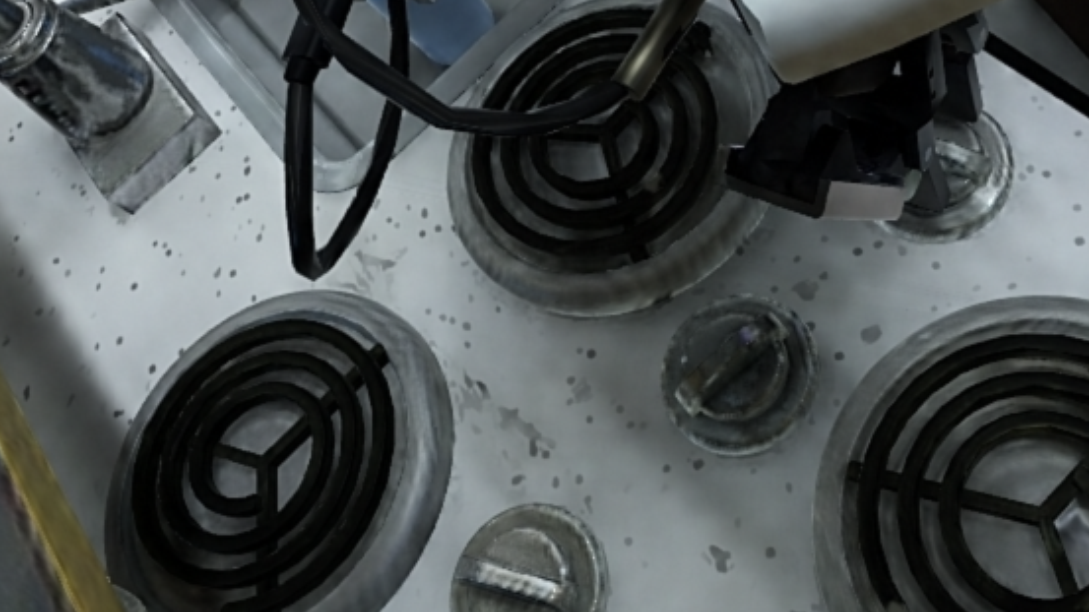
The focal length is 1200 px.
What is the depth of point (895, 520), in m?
0.350
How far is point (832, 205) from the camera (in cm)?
29.2
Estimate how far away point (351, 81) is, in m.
0.606
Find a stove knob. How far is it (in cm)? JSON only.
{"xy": [536, 581], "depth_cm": 36.1}
